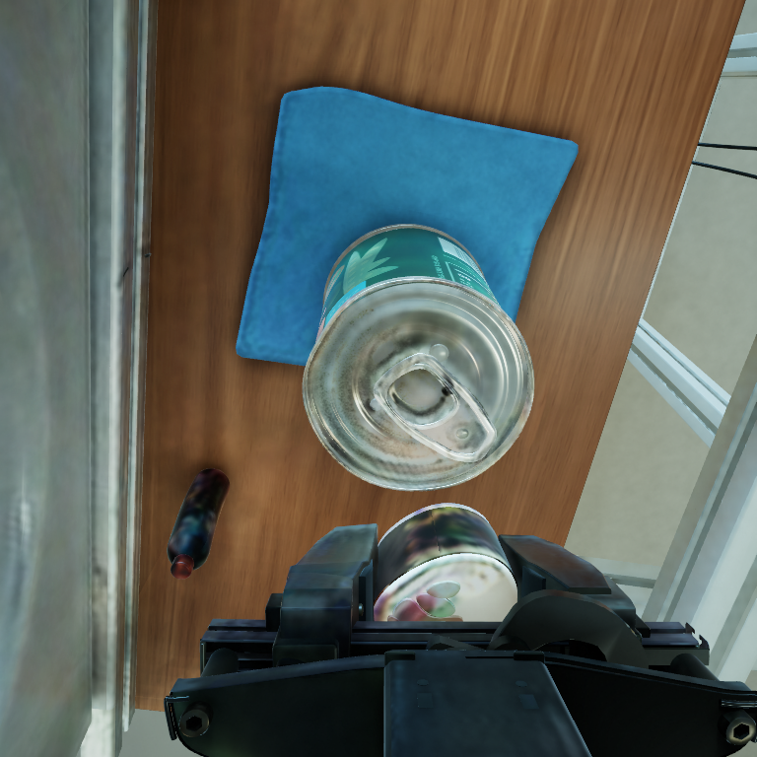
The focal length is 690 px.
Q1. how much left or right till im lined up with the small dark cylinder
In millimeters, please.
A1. Left by 89 millimetres.

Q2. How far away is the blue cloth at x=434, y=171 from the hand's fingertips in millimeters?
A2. Around 149 millimetres.

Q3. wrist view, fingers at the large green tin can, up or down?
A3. Up.

